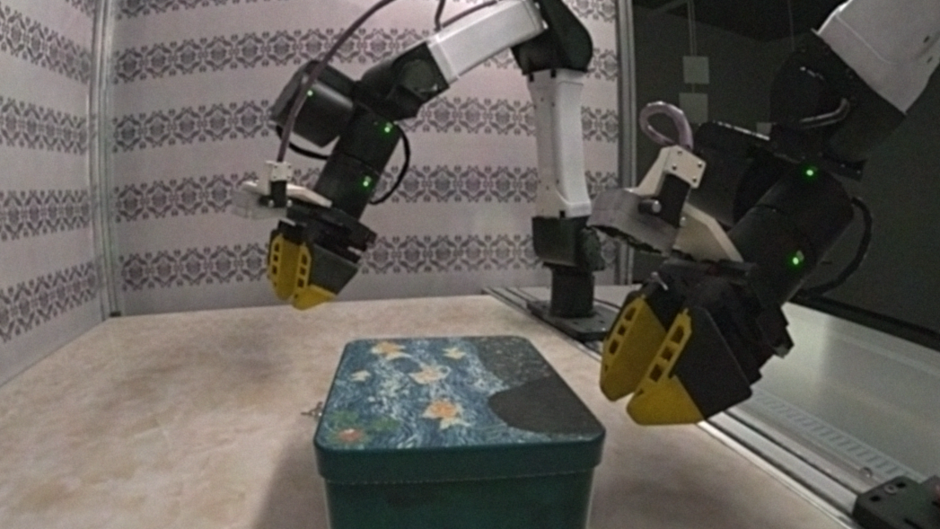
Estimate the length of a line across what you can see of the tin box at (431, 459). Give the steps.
Real size ≈ 12.2 cm
Edges: (315, 463), (603, 454)
Apparent size = √((603 - 315)² + (463 - 454)²) = 288 px
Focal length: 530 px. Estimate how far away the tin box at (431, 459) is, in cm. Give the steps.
Distance from the camera = focal length × real size / apparent size = 530 × 12.2 / 288 = 22.5 cm
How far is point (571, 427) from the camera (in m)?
0.225
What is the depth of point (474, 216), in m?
0.986
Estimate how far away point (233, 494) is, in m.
0.304
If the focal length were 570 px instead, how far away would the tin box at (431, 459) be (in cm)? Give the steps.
Distance from the camera = focal length × real size / apparent size = 570 × 12.2 / 288 = 24.1 cm
